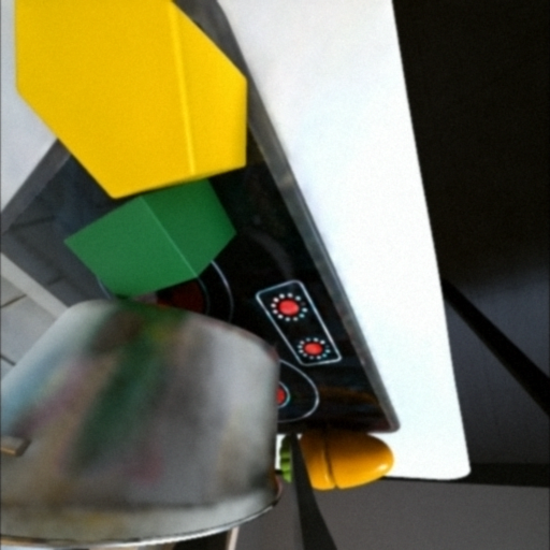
Q1. Tell me the sideways distance I'd have to cover to line up with the toy carrot. Report lengths in metres.
A1. right by 0.064

Q2. How far does the spot at [286, 402] sit from the gripper fingertips? Report lengths in metres.
A2. 0.080

Q3. Sideways adjustment for the spot at [274, 220]? Report lengths in metres.
A3. right by 0.006

Q4. Give me the in-plane correction for aiming the gripper at the spot at [247, 191]. Report lengths in metres.
A4. left by 0.005 and up by 0.117

Q5. The toy carrot: still ahead of the fingertips after they advance 0.07 meters in the direction they face?
A5. No.

